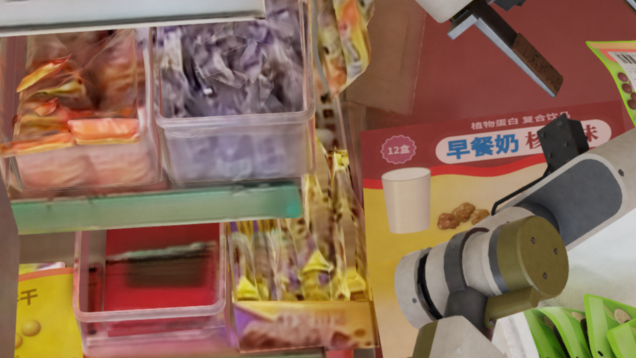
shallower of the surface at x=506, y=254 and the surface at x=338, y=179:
surface at x=506, y=254
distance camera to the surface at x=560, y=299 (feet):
8
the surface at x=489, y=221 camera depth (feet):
6
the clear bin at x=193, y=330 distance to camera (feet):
9
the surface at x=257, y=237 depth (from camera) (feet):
9
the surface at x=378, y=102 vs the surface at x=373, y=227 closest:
surface at x=373, y=227
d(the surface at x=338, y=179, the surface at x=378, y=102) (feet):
1
